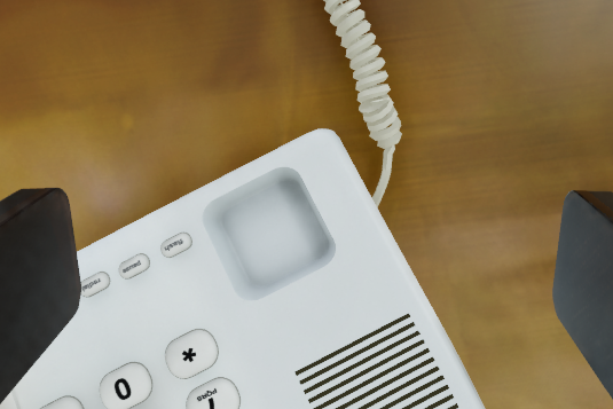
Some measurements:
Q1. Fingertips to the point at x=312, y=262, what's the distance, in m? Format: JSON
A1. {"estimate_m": 0.108}

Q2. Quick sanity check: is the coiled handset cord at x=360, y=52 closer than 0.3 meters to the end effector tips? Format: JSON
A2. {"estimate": true}

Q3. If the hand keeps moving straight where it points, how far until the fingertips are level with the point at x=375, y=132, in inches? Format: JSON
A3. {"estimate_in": 4.4}

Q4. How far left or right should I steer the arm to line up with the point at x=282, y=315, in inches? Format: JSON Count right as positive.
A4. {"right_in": -0.6}

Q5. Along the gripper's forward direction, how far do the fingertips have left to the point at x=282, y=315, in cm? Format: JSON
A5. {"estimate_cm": 7.8}

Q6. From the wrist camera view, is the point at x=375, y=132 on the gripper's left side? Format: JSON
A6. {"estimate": false}

